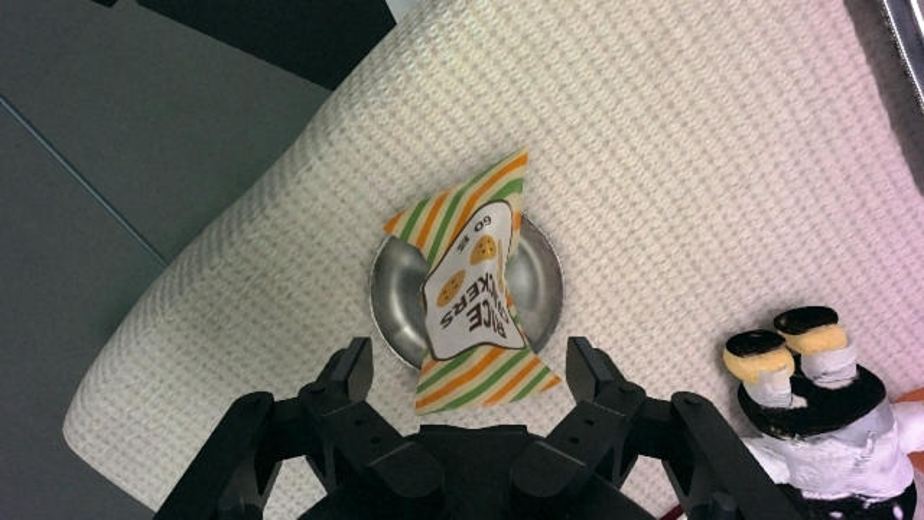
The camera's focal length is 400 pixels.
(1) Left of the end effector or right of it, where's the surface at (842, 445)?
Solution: right
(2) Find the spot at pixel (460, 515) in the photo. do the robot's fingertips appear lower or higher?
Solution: higher
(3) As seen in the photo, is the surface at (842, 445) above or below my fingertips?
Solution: below
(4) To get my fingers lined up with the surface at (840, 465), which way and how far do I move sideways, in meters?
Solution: 0.244 to the right
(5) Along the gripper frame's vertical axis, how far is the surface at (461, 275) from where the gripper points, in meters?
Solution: 0.018 up
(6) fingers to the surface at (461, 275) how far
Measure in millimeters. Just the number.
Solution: 60
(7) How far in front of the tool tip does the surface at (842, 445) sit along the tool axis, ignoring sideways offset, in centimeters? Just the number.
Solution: 5.4
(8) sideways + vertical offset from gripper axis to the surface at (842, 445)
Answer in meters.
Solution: 0.242 to the right and 0.096 down
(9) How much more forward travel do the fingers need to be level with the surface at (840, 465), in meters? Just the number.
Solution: 0.053
